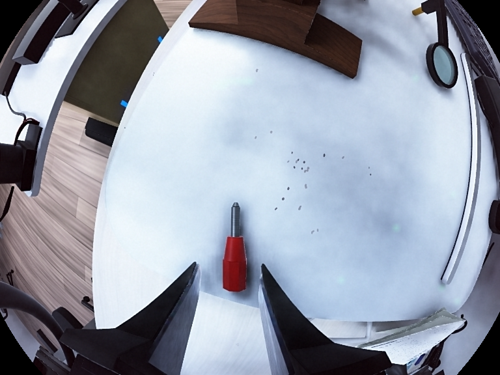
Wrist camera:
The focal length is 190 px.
whats the distance to the magnifier from the gripper fingers
(Unit: cm) About 24 cm
Give the end-effector-frame move to pixel (224, 219), all three parts. (Unit: cm) Left: 0 cm, up: 2 cm, forward: 2 cm
How much reach is still needed along the approach axis to get level with pixel (155, 202) in cm? About 2 cm
Estimate the distance from the camera to pixel (298, 247). (Unit: cm) About 11 cm
Relative to the claw's center line in the wrist camera, how far up or down is pixel (155, 202) in cm? Up: 3 cm
